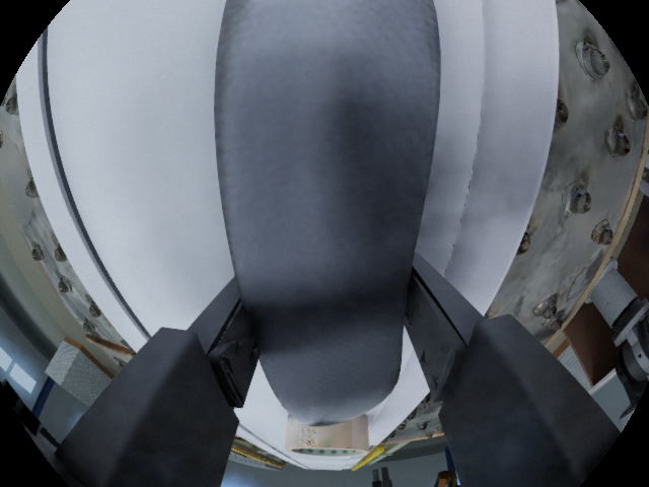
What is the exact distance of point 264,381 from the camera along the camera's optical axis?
0.567 ft

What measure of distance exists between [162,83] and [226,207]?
67 mm

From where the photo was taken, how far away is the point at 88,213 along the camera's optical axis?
88 mm

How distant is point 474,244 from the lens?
0.10m

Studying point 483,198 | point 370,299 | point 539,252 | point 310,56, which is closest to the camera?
point 310,56

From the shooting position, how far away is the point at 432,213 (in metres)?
0.09

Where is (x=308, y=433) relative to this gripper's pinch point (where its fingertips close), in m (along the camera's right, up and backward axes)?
(-0.018, -0.174, -0.115)

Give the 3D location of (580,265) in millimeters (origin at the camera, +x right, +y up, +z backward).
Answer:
(293, -25, -165)

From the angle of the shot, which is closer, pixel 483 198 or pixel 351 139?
pixel 351 139

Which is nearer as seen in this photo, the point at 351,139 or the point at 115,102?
the point at 351,139

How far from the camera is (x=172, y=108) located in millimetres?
64

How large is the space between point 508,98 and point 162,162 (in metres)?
0.14

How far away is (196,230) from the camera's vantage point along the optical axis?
92 millimetres

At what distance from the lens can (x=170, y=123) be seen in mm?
67

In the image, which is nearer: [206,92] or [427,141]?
[427,141]

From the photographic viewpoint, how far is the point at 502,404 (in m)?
0.02

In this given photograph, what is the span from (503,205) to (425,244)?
0.04m

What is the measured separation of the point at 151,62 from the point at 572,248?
13.17 inches

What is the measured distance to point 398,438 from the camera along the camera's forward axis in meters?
0.56

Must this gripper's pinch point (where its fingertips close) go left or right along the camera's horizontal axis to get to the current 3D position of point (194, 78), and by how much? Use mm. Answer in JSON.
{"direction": "left", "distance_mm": 46}

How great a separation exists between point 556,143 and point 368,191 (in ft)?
0.60

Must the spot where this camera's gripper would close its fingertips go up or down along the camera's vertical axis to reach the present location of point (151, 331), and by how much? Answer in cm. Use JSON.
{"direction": "down", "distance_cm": 5.6}

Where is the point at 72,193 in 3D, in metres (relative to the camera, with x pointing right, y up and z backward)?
(-0.140, 0.028, -0.081)

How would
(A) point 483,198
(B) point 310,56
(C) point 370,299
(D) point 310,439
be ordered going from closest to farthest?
1. (B) point 310,56
2. (C) point 370,299
3. (A) point 483,198
4. (D) point 310,439

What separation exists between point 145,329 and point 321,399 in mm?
166

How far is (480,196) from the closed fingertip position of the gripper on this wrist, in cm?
7.3

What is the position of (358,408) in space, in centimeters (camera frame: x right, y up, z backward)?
(1.3, -6.2, -7.6)
